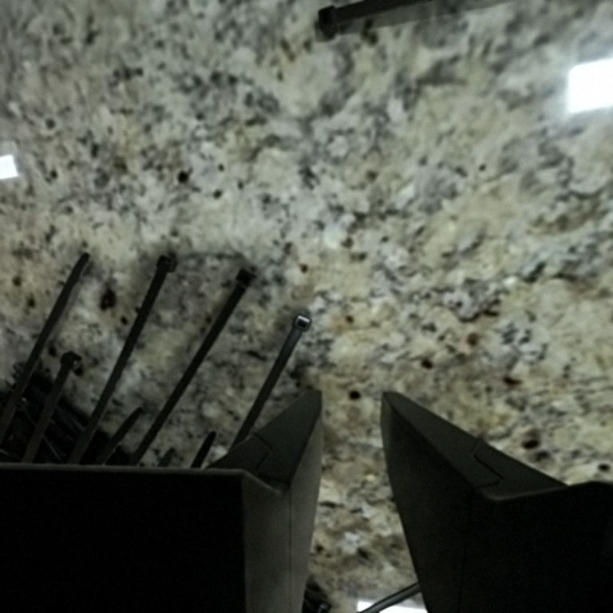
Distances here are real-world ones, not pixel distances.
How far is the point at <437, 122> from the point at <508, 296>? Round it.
7 cm
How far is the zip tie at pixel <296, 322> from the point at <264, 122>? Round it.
8 cm
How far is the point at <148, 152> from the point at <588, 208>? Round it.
17 cm
